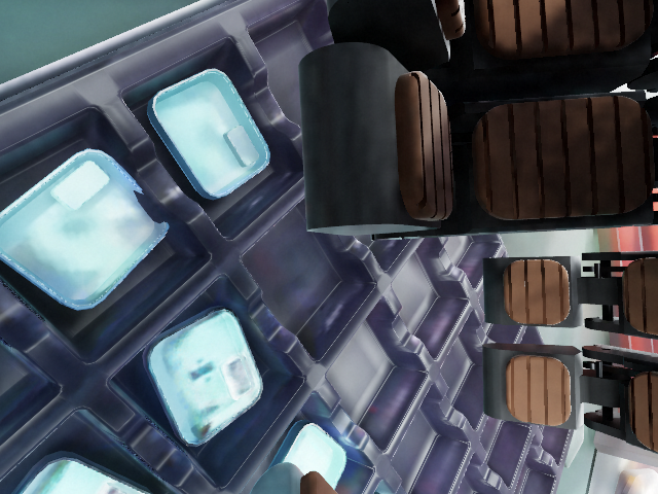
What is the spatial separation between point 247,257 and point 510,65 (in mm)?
138

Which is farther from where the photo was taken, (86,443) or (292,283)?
(292,283)

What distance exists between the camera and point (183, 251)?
156 mm

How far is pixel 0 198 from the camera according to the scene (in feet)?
0.407

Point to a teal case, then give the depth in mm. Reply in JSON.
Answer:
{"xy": [74, 238], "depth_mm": 135}

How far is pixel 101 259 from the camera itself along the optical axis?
0.461 ft

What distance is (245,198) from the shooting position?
181mm

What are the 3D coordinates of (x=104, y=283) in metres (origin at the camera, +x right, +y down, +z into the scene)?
(-0.077, 0.012, 0.139)

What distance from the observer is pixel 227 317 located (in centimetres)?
16.8

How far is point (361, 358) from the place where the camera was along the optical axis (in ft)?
0.743

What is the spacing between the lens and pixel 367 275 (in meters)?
0.205

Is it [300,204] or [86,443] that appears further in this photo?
[300,204]

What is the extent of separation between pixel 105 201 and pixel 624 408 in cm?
16.7

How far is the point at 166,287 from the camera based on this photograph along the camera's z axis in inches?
5.54

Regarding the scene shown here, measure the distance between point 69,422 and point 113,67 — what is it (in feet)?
0.376

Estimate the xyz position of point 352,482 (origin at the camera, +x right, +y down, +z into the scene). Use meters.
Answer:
(0.011, 0.114, 0.199)

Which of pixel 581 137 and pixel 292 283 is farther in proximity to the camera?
pixel 292 283

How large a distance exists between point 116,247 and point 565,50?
5.53 inches
